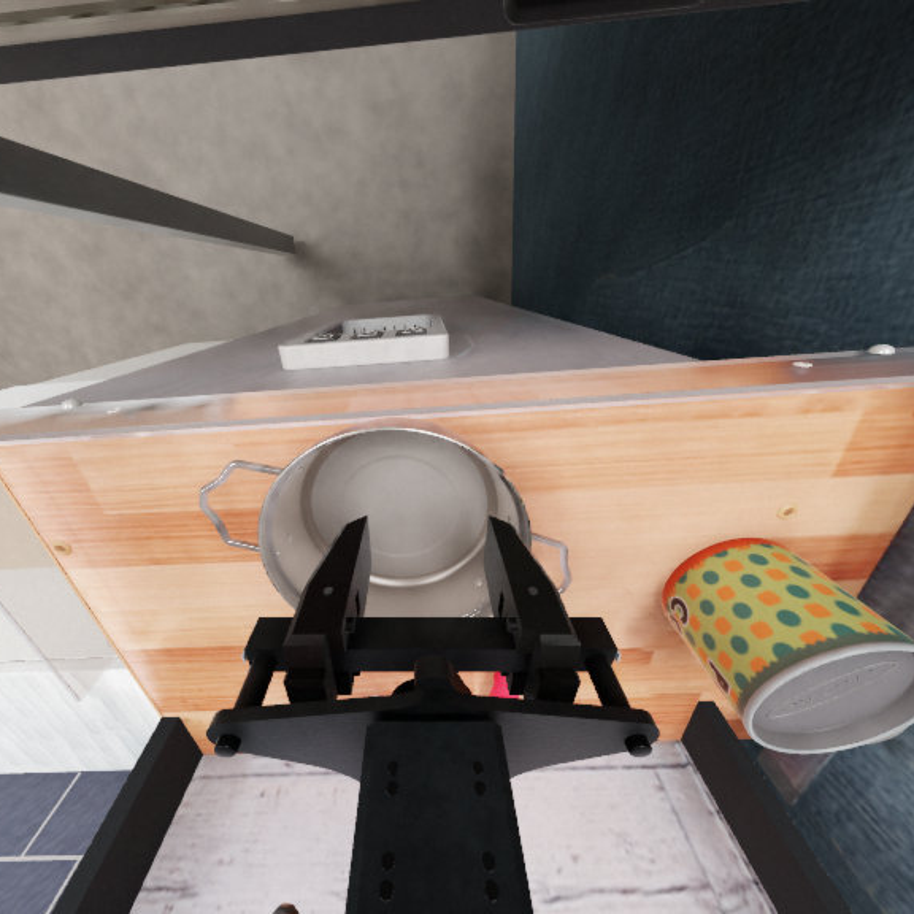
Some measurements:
For the fingers to line up with pixel (851, 348), the hand should shift 0.226 m to the right.
Compared with the jaws, pixel (695, 138) is off to the right.
For the jaws to point directly at pixel (695, 138), the camera frame direction is up.
